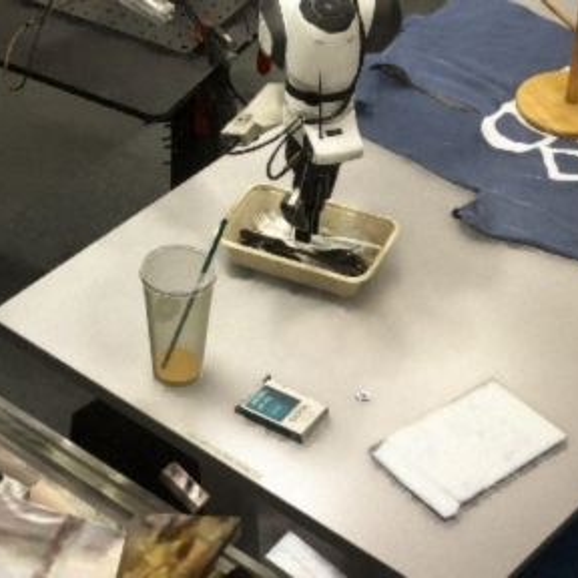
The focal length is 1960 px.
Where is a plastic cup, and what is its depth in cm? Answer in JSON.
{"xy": [183, 342], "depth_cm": 239.4}
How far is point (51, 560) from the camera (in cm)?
211.1
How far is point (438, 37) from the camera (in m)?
3.06
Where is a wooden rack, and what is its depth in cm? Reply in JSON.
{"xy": [556, 97], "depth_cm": 290.2}
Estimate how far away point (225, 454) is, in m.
2.36
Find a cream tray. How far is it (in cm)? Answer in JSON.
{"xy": [261, 197], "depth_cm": 269.8}
